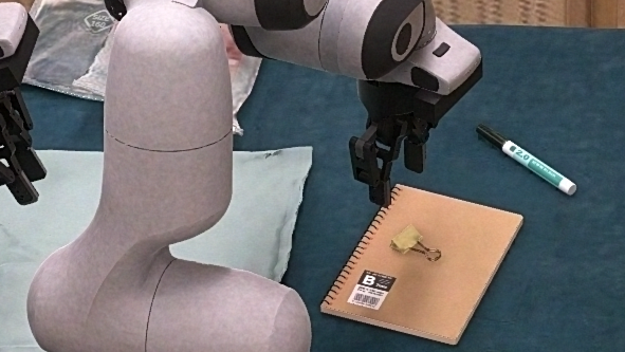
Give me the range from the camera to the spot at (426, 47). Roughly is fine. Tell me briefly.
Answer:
10 feet from the camera.
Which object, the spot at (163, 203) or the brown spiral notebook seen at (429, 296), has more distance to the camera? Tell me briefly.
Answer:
The brown spiral notebook seen at (429, 296) is further away.
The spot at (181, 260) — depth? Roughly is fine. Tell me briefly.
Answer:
It's about 9 feet away.
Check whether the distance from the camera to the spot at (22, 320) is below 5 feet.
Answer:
no
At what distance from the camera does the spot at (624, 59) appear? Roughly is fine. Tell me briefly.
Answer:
12 feet from the camera.
